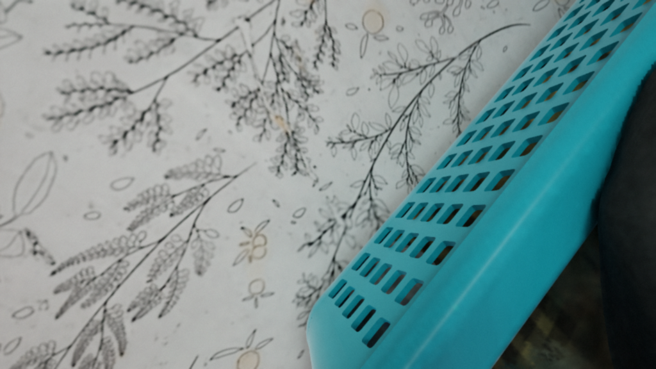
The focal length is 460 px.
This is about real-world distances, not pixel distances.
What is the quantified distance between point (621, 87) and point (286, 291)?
0.12 meters

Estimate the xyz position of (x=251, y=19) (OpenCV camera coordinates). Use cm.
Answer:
(-2.6, -5.6, 15.7)

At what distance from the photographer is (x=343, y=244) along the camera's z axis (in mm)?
176

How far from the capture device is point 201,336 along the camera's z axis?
159 mm

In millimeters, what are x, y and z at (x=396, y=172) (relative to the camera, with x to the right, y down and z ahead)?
(28, -5, 183)

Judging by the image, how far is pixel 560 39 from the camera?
177 mm

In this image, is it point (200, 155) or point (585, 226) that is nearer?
point (585, 226)

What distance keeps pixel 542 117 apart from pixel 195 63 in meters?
0.11

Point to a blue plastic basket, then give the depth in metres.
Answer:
(564, 175), 0.076 metres

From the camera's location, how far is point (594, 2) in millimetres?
183

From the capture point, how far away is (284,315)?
170 millimetres

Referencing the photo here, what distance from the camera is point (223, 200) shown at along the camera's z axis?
15.8 centimetres

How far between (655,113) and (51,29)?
5.93 inches

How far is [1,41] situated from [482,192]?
0.14m

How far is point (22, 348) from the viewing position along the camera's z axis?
5.45 inches

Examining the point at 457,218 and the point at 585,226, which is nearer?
the point at 585,226

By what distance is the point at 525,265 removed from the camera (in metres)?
0.07

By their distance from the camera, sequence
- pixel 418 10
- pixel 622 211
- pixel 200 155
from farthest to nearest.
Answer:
pixel 418 10 > pixel 200 155 > pixel 622 211
